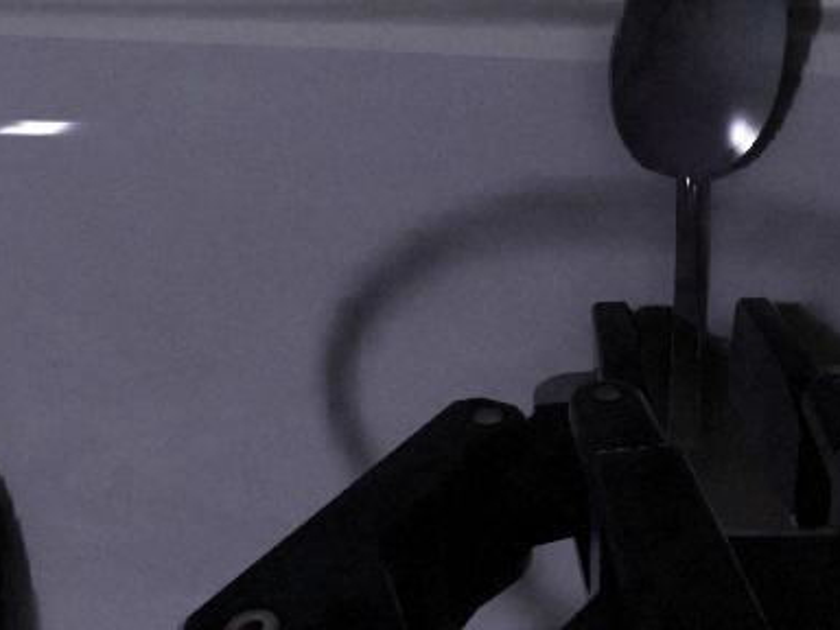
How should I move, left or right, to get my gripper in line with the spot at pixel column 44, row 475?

The spot at pixel column 44, row 475? left.

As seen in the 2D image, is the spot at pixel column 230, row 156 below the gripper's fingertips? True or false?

False.

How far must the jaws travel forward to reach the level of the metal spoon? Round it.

2 cm.

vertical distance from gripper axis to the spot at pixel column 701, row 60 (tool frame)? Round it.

Approximately 6 cm up.

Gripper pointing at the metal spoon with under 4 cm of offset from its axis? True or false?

False.

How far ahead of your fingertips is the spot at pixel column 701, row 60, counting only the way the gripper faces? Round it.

2 cm.

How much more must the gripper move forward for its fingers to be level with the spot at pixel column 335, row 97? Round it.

2 cm ahead.

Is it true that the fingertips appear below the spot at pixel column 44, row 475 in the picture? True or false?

False.

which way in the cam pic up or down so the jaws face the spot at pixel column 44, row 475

Should be down.

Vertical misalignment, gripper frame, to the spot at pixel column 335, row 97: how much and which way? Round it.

Should be 5 cm up.

